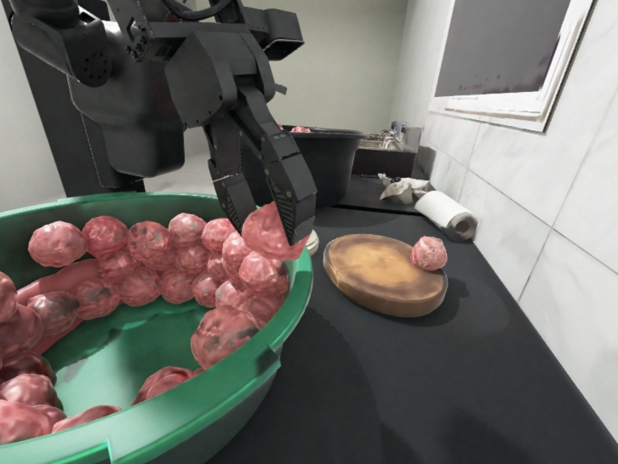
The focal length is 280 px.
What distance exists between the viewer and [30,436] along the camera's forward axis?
216 mm

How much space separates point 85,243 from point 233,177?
0.286 meters

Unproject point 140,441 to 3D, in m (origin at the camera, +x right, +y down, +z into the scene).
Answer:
(-0.093, 0.116, 0.155)

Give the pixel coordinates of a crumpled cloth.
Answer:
(418, 186)

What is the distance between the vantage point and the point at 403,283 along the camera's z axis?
50.7cm

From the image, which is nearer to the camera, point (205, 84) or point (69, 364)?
point (205, 84)

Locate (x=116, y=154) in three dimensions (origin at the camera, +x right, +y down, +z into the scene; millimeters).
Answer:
(-533, -216, 762)

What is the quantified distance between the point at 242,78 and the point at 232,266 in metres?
0.269

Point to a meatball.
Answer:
(257, 239)

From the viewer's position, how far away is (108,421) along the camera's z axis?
0.535ft

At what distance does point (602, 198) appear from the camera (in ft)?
1.217

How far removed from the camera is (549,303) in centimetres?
44.6

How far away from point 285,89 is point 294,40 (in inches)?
33.68

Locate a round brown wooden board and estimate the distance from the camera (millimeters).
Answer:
(380, 283), 503 millimeters

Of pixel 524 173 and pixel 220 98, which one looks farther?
pixel 524 173

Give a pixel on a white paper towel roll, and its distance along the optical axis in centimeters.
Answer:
(446, 215), 76.1 centimeters

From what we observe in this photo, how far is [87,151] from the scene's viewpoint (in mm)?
800

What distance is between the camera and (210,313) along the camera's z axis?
27.0cm

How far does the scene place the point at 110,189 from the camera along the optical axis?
0.848 m

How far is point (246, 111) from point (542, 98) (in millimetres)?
594

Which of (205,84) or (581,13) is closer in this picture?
(205,84)
